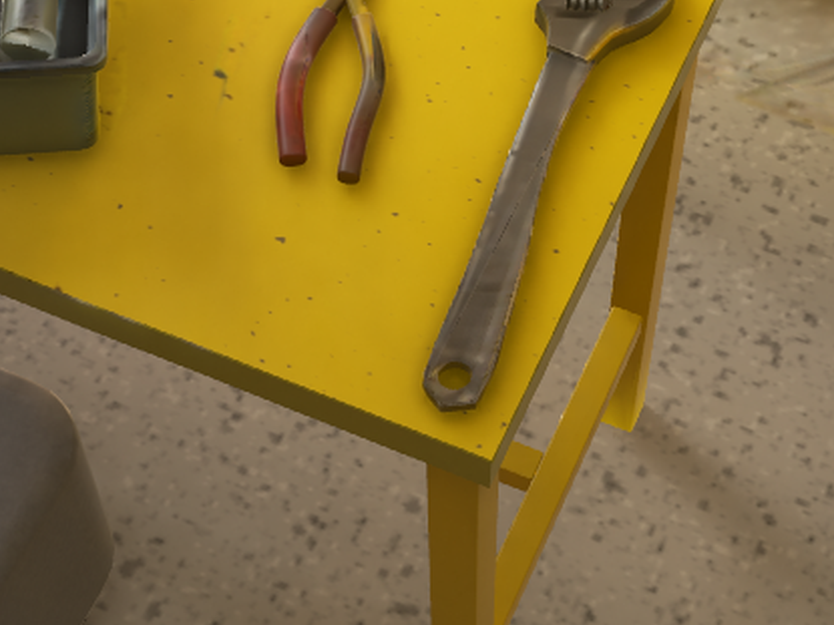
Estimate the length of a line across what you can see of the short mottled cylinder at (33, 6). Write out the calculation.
Real size: about 2.9 cm
Opposite edges: (2, 4), (57, 8)
Size in pixels = sqrt((57 - 2)^2 + (8 - 4)^2) = 55 px
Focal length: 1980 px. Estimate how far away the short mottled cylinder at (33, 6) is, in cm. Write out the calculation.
Depth = focal length * real size / size in pixels = 1980 * 2.9 / 55 = 104.4 cm
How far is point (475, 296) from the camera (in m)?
1.071
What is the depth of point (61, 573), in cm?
142.0
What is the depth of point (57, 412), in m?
1.388
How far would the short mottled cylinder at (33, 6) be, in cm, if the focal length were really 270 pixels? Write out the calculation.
Depth = focal length * real size / size in pixels = 270 * 2.9 / 55 = 14.2 cm
